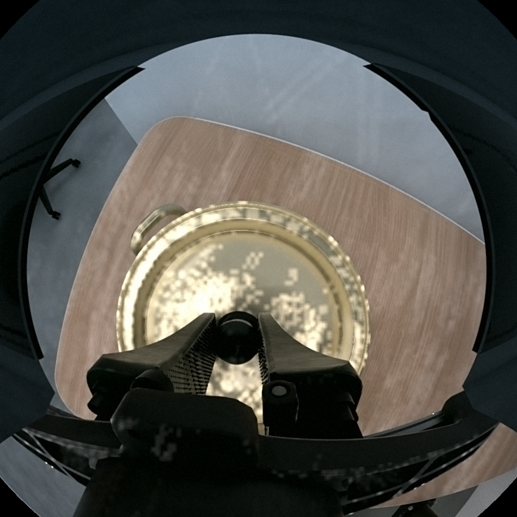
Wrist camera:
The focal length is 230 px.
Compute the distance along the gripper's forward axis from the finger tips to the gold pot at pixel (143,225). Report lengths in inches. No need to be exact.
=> Looks like 2 in.
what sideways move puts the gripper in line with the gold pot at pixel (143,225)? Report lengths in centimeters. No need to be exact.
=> 7 cm to the left to line up with the gold pot at pixel (143,225).
